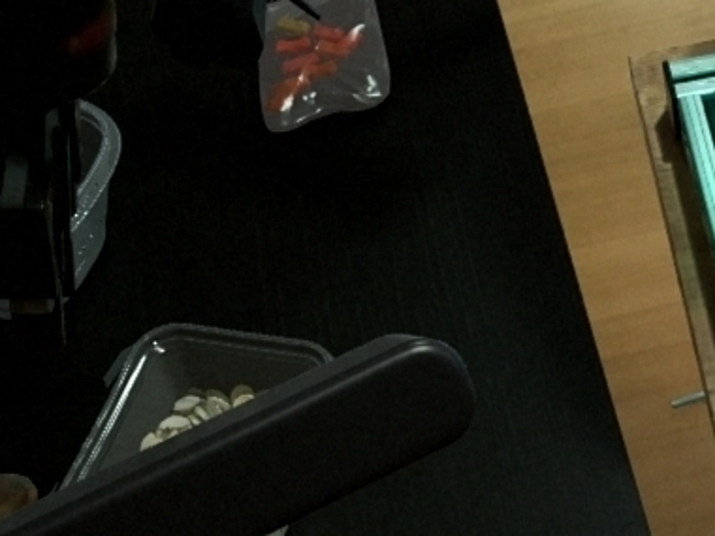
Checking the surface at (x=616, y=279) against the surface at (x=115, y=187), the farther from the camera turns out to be the surface at (x=616, y=279).
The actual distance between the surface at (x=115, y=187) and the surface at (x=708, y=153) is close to 0.45 metres.
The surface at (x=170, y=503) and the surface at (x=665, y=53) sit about 1.06 metres from each other.
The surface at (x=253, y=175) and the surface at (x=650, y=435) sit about 0.81 metres from each other.
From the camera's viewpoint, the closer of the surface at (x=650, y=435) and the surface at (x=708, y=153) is the surface at (x=708, y=153).
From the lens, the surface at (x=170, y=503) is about 0.61 metres away.
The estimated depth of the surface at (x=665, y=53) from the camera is 1.62 metres.
